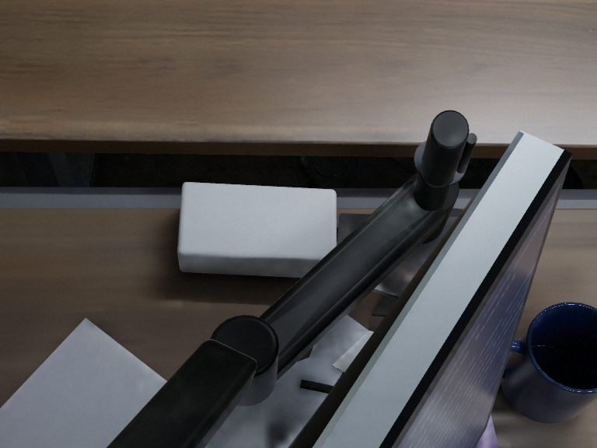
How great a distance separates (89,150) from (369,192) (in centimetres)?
27.1

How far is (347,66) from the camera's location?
3.216ft

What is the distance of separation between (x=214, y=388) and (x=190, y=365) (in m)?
0.02

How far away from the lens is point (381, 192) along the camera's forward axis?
983mm

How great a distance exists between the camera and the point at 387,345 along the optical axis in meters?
0.40

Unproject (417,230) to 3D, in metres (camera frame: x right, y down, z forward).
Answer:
(0.101, 0.006, 0.861)

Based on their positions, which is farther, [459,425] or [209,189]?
[209,189]

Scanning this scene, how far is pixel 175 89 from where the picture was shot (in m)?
0.96

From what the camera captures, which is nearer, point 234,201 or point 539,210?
point 539,210

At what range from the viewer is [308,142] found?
941mm

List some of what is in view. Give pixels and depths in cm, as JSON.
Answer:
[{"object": "monitor", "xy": [434, 326], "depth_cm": 40.3}, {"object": "white flat box", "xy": [238, 245], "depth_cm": 89.8}]

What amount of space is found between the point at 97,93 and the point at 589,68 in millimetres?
480

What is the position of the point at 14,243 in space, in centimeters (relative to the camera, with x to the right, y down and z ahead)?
(-26.4, 1.8, 93.8)

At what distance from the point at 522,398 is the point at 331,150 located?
28.6 cm

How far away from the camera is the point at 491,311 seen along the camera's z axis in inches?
17.61

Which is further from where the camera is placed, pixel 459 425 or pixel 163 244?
pixel 163 244

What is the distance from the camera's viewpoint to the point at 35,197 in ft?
3.16

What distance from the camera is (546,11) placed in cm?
102.2
